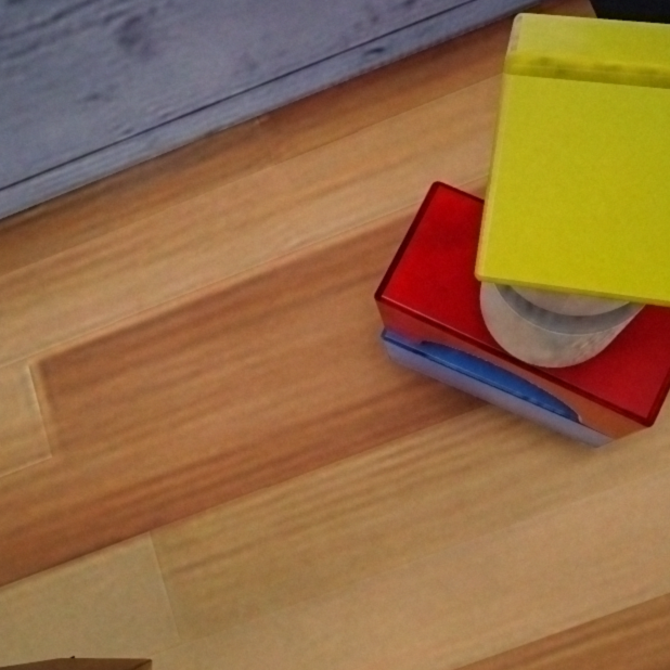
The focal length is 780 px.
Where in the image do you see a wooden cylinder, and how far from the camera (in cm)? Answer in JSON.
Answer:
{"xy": [526, 320], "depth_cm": 12.7}

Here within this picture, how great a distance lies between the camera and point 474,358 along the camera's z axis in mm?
186

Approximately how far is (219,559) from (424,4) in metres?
0.162

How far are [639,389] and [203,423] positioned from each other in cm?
12.0

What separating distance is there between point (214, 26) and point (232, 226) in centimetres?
5.8

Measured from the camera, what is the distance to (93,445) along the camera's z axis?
0.737 ft

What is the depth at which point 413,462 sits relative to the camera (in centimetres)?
21.1

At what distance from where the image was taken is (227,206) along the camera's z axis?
235 mm

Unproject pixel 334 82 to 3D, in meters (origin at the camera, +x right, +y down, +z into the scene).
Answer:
(0.000, -0.076, 0.237)

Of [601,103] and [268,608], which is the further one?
[268,608]

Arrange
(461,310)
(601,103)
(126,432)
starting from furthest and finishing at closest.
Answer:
(126,432) → (461,310) → (601,103)

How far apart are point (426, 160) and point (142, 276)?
0.298 feet

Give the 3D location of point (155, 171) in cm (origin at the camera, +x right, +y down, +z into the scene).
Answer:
(-5.5, -5.0, 24.1)

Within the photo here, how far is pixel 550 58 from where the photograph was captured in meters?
0.082

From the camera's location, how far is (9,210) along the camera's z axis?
24.2 cm

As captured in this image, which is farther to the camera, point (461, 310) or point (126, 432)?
point (126, 432)

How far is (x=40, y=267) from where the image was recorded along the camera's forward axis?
9.42 inches

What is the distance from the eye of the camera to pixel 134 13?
0.182m
